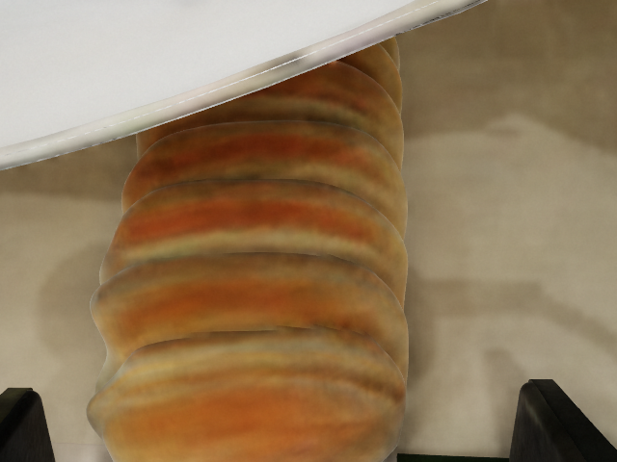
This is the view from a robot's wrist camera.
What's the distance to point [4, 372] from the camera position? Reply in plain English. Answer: The camera is 18 cm from point [4, 372].
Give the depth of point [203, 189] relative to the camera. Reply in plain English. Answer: The camera is 15 cm from point [203, 189].
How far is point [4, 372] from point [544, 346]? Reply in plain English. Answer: It's about 12 cm.
